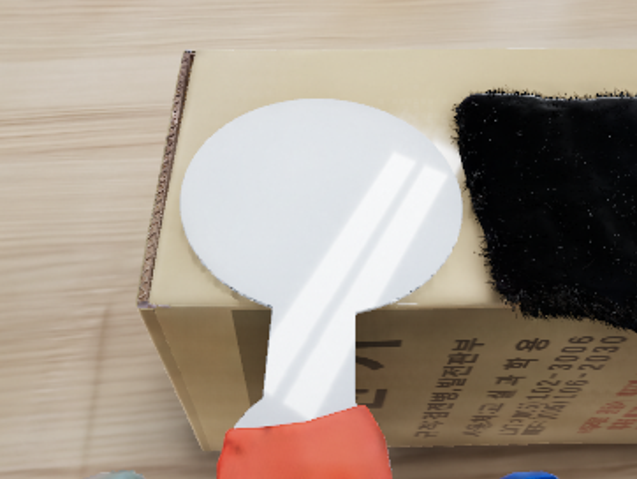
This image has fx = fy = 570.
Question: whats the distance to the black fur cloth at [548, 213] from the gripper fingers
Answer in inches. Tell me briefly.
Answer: 3.2 inches.

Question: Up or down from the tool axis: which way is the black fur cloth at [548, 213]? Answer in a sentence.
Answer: Shift up.

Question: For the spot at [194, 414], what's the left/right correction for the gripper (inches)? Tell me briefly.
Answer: Estimate: 1.5 inches left.

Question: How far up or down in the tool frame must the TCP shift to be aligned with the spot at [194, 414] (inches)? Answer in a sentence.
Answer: Go 1.2 inches down.

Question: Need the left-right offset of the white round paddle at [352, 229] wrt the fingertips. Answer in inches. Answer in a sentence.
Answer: My estimate is 0.3 inches right.

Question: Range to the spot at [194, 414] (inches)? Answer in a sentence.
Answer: It's roughly 6.8 inches from the lens.

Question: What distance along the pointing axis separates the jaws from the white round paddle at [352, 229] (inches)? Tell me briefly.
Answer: Something like 1.8 inches.

